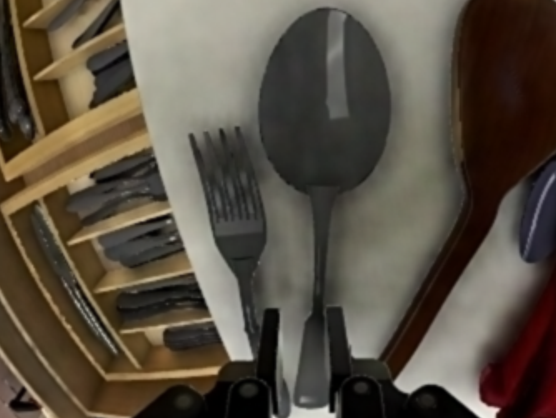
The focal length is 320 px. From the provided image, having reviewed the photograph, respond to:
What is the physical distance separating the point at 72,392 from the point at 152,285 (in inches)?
8.94

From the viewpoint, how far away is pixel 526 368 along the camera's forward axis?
117mm

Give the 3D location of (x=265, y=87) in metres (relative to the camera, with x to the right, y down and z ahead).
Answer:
(-0.004, -0.040, 0.101)

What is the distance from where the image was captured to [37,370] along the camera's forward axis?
1.042ft

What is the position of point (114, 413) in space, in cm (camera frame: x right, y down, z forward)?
(-24.5, 28.4, 35.9)

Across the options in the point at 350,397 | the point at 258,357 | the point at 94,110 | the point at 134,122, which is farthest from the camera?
the point at 134,122

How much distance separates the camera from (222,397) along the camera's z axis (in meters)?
0.083

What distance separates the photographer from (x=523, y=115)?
95mm

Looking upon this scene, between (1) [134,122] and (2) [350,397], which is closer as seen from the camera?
(2) [350,397]

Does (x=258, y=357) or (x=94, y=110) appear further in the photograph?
(x=94, y=110)

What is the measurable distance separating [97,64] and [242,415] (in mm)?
339

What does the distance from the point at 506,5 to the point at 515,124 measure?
4.6 cm

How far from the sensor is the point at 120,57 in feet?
0.909

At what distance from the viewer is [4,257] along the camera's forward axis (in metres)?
0.307

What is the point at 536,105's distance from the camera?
94 mm

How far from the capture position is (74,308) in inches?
14.89

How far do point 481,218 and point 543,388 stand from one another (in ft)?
0.282
